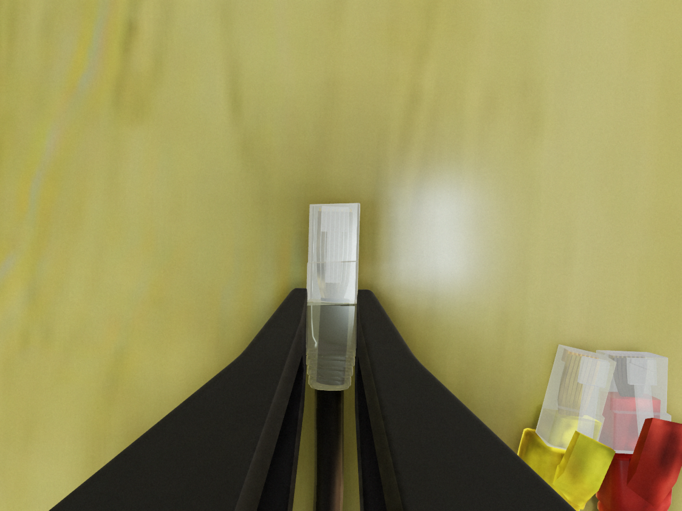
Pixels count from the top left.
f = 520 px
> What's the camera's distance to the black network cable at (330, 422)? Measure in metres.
Roughly 0.116 metres.
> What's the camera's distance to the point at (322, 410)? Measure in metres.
Roughly 0.117 metres.
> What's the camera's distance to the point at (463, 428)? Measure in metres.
Roughly 0.064 metres.
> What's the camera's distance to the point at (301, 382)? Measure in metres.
Roughly 0.106 metres.
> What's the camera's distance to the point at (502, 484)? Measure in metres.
Roughly 0.054 metres.
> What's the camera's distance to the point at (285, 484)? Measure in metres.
Roughly 0.095 metres.
